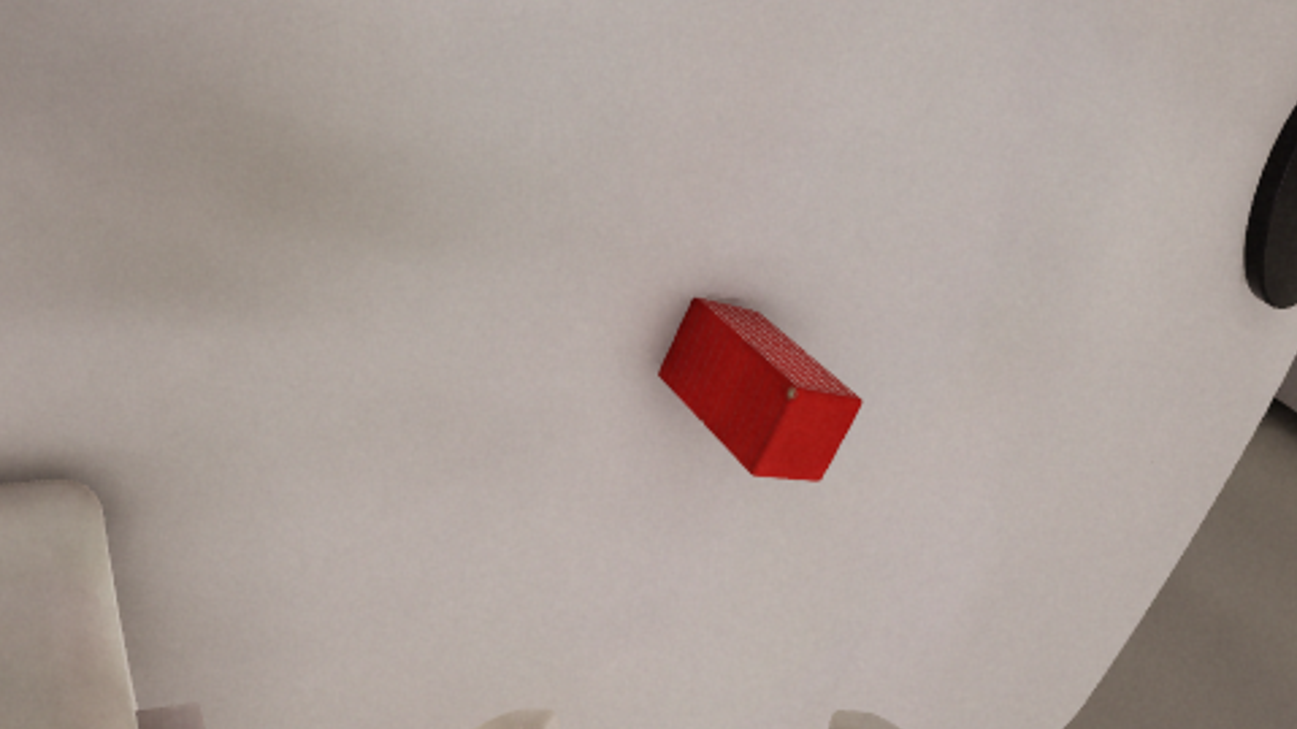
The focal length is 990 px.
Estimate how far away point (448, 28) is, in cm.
15.3
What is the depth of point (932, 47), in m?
0.211
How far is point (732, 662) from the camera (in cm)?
29.7
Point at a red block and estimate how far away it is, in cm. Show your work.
Pixel: (718, 378)
Edges: (679, 328), (833, 459)
Size in the image = sqrt((833 - 679)^2 + (459 - 328)^2) = 202 px
Physical size: about 4.4 cm
Depth = focal length * physical size / size in the image = 990 * 4.4 / 202 = 21.6 cm
